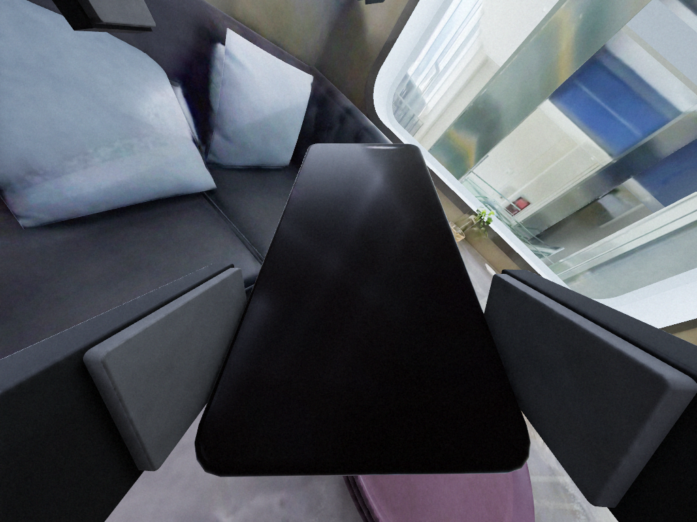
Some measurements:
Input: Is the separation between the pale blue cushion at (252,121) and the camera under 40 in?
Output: yes
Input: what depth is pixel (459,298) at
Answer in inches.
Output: Pixel (459,298) is at a depth of 2.6 in.
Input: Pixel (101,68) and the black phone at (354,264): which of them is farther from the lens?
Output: Between pixel (101,68) and the black phone at (354,264), the more distant from the lens is pixel (101,68).
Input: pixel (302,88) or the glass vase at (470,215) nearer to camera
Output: Pixel (302,88) and the glass vase at (470,215) differ in depth, and the closer of them is pixel (302,88).
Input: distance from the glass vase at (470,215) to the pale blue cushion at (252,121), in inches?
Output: Straight-line distance, the glass vase at (470,215) to the pale blue cushion at (252,121): 39.4 in.
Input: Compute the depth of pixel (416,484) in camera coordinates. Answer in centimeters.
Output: The depth of pixel (416,484) is 20.6 cm.
